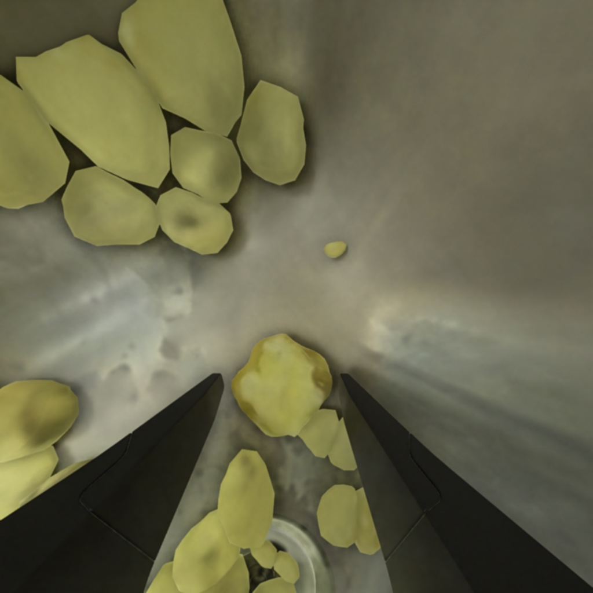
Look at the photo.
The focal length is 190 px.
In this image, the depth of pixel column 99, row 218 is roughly 73 mm.
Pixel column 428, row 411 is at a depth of 98 mm.
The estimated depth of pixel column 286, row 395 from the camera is 82 mm.
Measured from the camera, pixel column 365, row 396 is 72 mm away.
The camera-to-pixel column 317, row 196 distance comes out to 97 mm.
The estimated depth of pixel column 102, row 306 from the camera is 98 mm.
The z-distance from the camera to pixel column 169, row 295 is 103 mm.
